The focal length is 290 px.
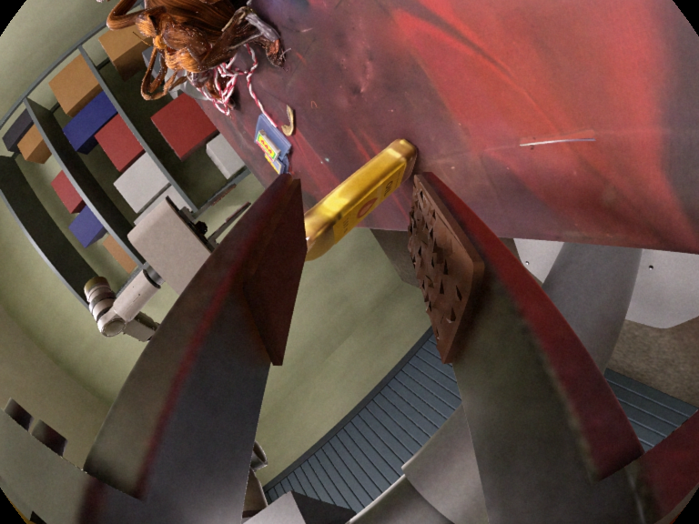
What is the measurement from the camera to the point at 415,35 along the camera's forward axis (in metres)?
0.134

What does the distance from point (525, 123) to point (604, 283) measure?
307 mm

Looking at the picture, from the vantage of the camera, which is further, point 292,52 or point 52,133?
point 52,133

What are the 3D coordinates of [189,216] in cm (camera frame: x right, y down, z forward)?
(-23.5, -6.8, 37.3)

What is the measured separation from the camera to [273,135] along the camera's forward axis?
40.0cm

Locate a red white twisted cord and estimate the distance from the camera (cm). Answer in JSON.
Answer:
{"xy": [230, 82], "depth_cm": 35.2}

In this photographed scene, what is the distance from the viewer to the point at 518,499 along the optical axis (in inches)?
0.89

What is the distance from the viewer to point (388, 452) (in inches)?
59.30

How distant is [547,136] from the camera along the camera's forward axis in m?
0.122

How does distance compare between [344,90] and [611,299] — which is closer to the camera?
[344,90]

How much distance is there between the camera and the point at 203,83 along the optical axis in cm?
34.1

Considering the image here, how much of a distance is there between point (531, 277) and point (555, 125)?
13.6cm

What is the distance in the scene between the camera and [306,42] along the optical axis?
0.202 m

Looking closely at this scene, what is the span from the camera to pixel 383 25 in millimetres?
142

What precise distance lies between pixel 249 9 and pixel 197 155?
1.728 meters

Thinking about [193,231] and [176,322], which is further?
[193,231]

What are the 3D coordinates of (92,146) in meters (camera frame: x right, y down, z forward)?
(-1.507, -0.675, 1.102)

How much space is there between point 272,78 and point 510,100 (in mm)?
279
